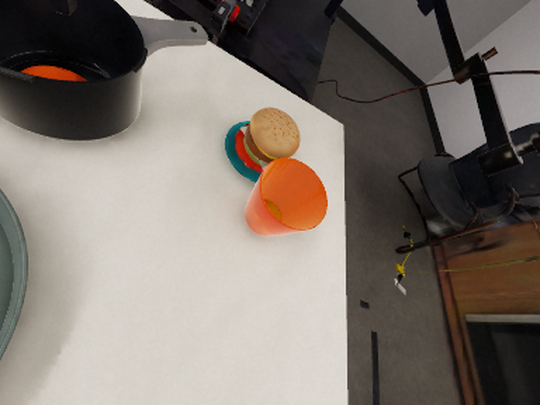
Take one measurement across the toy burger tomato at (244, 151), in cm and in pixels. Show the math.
Actual size ≈ 5.0 cm
Endpoints: (236, 135), (254, 170)
Apparent size = √((254 − 236)² + (170 − 135)²) = 39 px
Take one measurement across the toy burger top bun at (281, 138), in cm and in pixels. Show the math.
Actual size ≈ 6.3 cm
Endpoints: (256, 113), (295, 152)
Apparent size = √((295 − 256)² + (152 − 113)²) = 55 px
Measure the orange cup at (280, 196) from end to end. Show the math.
Actual size ≈ 8.4 cm
Endpoints: (248, 196), (327, 196)
Apparent size = 327 − 248 = 79 px
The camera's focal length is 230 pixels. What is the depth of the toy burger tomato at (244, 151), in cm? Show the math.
Distance from the camera = focal length × actual size / apparent size = 230 × 5.0 / 39 = 29.5 cm
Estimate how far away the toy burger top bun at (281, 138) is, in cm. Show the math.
Distance from the camera = focal length × actual size / apparent size = 230 × 6.3 / 55 = 26.3 cm
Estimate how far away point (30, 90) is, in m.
0.150
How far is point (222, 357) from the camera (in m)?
0.211
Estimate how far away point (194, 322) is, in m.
0.209
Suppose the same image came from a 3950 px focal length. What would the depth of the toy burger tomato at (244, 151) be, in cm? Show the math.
Distance from the camera = focal length × actual size / apparent size = 3950 × 5.0 / 39 = 506.4 cm
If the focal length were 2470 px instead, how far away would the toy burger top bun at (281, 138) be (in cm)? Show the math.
Distance from the camera = focal length × actual size / apparent size = 2470 × 6.3 / 55 = 282.9 cm
